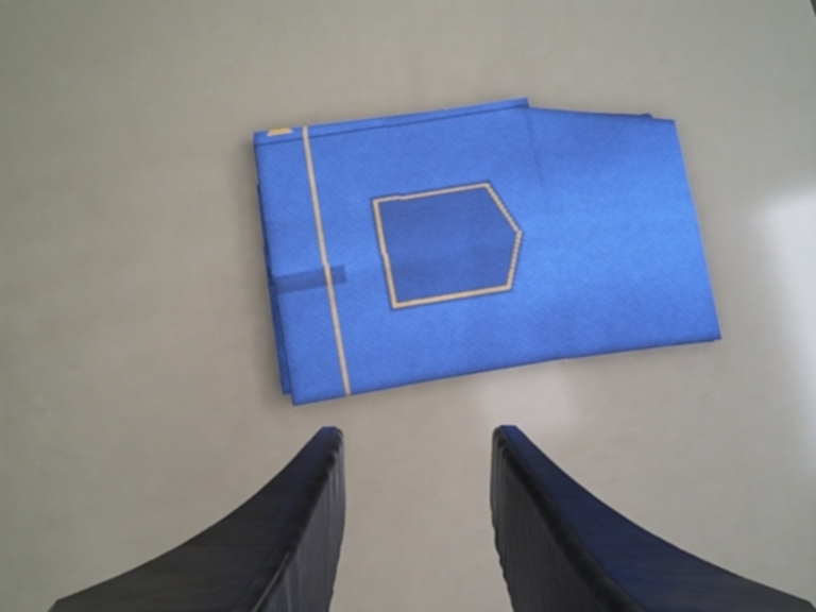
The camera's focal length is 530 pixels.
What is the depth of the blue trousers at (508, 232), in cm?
30.0
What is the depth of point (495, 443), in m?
0.110
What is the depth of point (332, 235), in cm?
29.5
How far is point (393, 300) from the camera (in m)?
0.291
